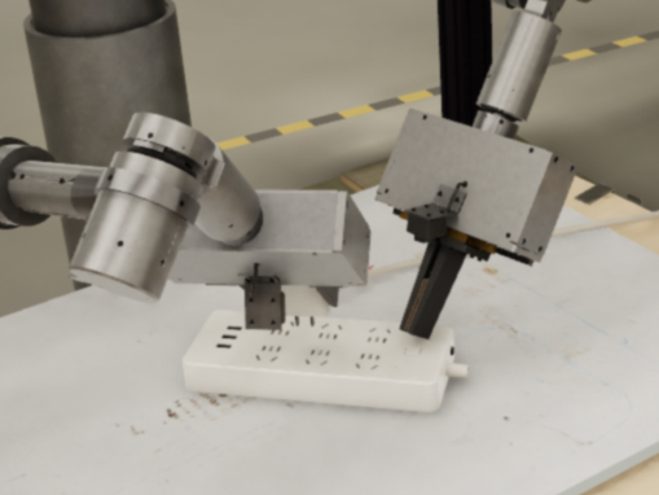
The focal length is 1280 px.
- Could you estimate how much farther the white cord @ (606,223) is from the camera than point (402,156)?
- 7.6 inches
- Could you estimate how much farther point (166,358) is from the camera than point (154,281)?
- 15.9 inches
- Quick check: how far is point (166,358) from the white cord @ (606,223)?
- 18.0 inches
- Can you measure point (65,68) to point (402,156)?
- 15.9 inches
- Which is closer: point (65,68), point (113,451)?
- point (113,451)
